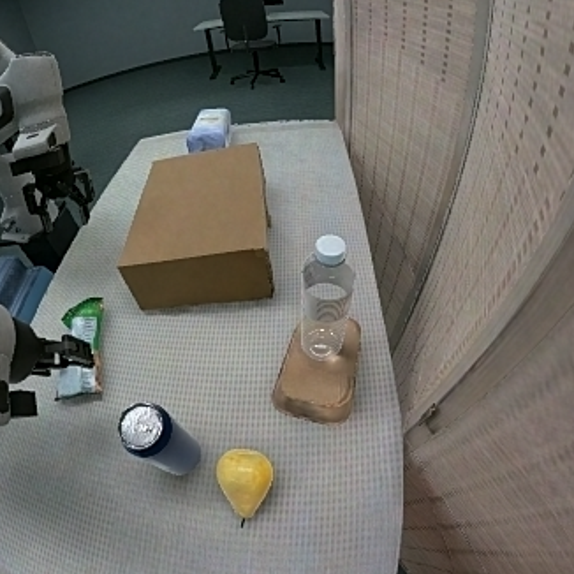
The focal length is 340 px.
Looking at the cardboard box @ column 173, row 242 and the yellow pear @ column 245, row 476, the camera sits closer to the yellow pear.
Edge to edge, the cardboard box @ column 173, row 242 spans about 0.28 meters.
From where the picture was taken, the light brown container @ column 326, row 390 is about 0.45 meters away.
